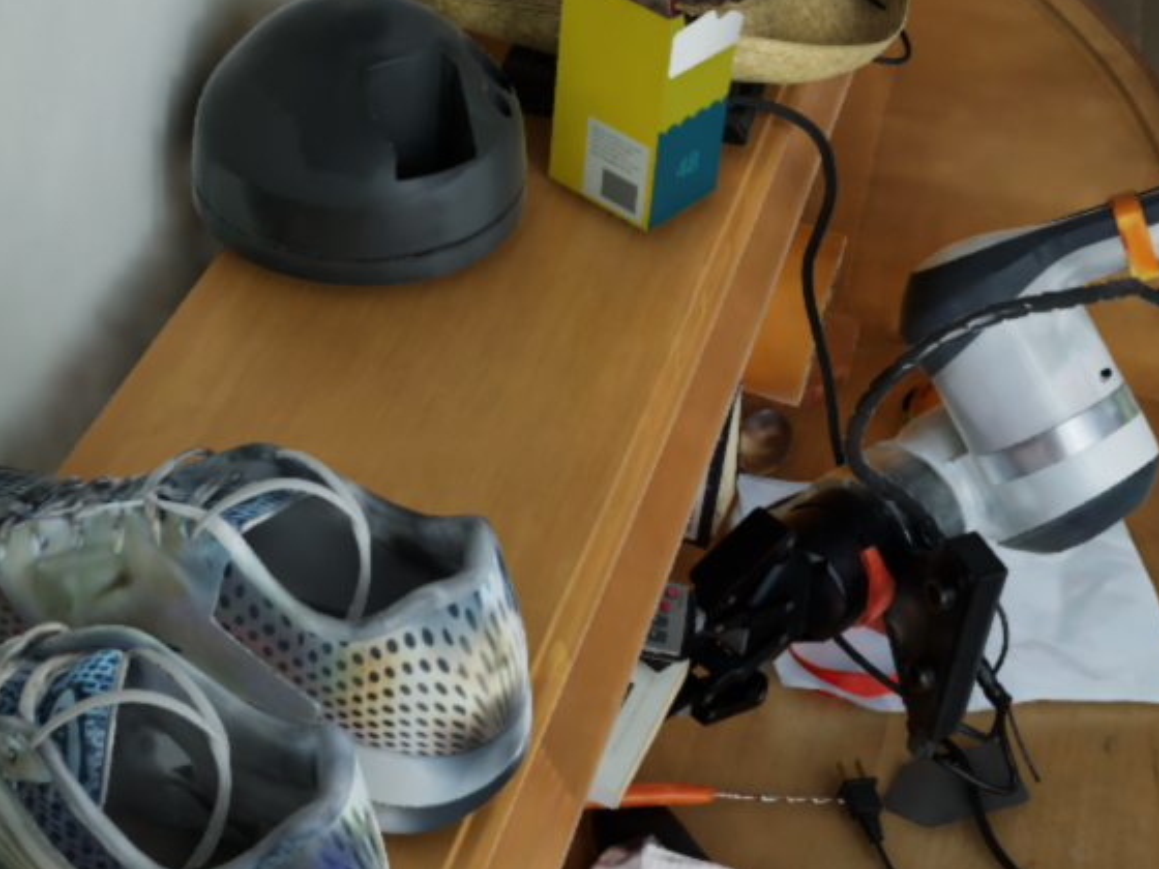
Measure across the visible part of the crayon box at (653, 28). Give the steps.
Actual size: about 8.5 cm
Opposite edges: (561, 27), (740, 29)
Apparent size = sqrt((740 - 561)^2 + (29 - 27)^2) = 179 px
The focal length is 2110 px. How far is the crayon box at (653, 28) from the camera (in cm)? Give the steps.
Distance = focal length * actual size / apparent size = 2110 * 8.5 / 179 = 100.2 cm
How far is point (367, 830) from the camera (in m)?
0.63
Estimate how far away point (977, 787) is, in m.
1.24
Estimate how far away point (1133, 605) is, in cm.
142.4
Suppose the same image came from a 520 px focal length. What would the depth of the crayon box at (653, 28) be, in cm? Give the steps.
Distance = focal length * actual size / apparent size = 520 * 8.5 / 179 = 24.7 cm
